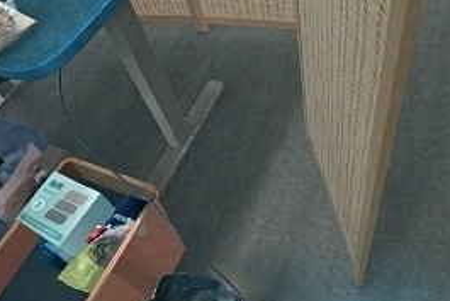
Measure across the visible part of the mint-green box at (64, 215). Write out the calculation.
Real size ≈ 14.6 cm
Edge pixels: (46, 239), (87, 187)
Size in pixels = √((87 - 46)² + (239 - 187)²) = 66 px
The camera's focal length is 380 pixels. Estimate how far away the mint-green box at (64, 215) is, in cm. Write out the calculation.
Distance from the camera = focal length · real size / size in pixels = 380 · 14.6 / 66 = 84.1 cm
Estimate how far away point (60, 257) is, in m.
0.935
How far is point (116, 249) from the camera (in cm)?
83.5
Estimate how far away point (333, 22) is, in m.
0.586
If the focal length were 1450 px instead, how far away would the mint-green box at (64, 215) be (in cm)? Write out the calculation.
Distance from the camera = focal length · real size / size in pixels = 1450 · 14.6 / 66 = 320.8 cm
